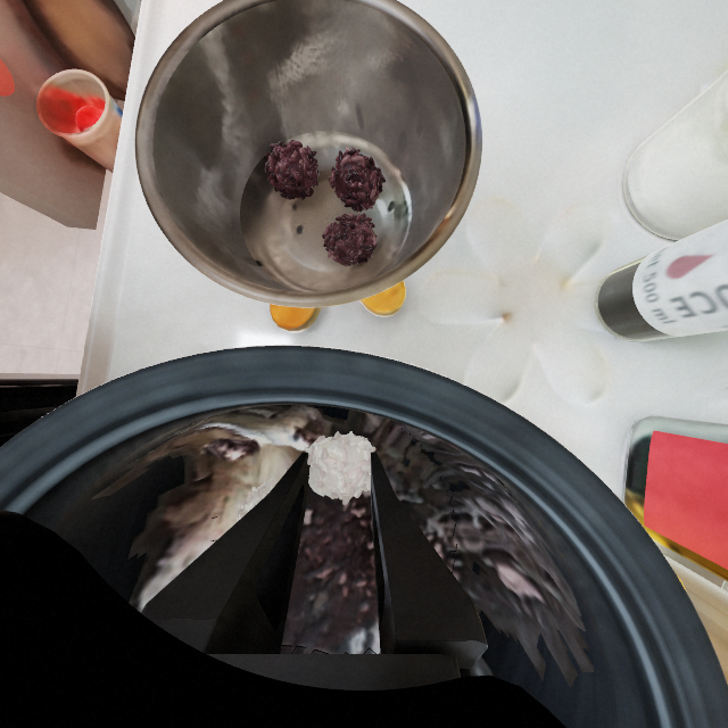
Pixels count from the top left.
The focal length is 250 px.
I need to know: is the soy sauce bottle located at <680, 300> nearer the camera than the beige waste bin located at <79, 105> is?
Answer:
yes
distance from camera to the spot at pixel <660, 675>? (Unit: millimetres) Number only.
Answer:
64
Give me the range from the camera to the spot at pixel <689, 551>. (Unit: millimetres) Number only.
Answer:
154
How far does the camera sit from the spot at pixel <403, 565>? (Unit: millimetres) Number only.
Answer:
66
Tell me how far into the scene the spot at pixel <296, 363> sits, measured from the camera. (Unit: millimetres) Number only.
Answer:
67
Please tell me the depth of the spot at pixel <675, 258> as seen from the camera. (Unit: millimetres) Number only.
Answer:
150
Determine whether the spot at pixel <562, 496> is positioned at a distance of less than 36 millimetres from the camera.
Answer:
no
